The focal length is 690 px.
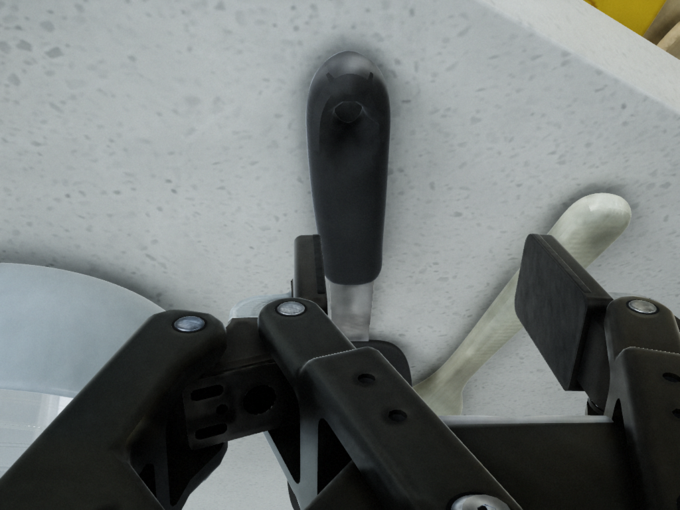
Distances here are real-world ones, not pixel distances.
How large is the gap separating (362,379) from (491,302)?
255 millimetres

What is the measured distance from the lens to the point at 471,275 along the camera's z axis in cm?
32.0

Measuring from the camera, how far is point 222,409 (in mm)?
118

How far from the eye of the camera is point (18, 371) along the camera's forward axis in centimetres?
23.9

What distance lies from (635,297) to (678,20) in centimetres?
26.3

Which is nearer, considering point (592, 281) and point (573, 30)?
point (592, 281)

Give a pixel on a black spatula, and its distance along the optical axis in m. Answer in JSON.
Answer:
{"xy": [356, 242], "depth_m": 0.262}

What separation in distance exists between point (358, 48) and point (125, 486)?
16.0 centimetres

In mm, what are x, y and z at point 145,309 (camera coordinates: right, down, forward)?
(-83, 23, 292)

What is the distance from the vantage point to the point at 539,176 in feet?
0.862

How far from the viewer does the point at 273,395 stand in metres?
0.122

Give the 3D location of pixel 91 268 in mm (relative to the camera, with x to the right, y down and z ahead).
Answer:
(-108, 6, 299)

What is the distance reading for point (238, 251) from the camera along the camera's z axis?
294 mm

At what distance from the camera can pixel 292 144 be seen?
0.241 m

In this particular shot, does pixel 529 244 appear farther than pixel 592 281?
Yes

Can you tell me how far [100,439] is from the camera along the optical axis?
0.284 ft

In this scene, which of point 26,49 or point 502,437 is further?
point 26,49

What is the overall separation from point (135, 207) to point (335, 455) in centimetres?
18.7
